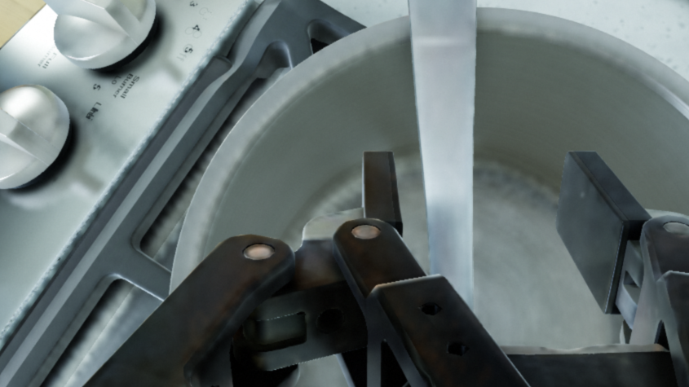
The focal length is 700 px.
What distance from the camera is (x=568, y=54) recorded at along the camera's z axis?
0.211 meters

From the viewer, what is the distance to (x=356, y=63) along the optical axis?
0.209m

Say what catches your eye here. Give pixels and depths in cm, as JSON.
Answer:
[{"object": "silver utensil", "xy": [448, 44], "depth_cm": 20.2}, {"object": "range knob", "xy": [127, 24], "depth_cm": 32.6}]

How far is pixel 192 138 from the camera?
307 mm

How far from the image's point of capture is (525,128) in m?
0.264

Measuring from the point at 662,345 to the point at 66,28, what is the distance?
0.316 metres

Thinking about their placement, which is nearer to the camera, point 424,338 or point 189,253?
point 424,338

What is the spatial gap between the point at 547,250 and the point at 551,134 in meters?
0.055

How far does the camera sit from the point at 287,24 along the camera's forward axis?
321mm

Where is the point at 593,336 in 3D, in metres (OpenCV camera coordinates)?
(0.100, 0.057, 0.279)

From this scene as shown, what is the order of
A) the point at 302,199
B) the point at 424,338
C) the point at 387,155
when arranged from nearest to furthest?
the point at 424,338 → the point at 387,155 → the point at 302,199

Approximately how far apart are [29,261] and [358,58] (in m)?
0.187

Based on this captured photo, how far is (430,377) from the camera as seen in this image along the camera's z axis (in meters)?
0.084

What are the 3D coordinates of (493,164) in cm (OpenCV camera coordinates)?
(6.3, -1.2, 29.5)

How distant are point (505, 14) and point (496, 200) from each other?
0.347 feet

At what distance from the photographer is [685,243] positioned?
11.9cm

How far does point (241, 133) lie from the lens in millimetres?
197

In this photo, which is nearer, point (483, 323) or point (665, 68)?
point (665, 68)
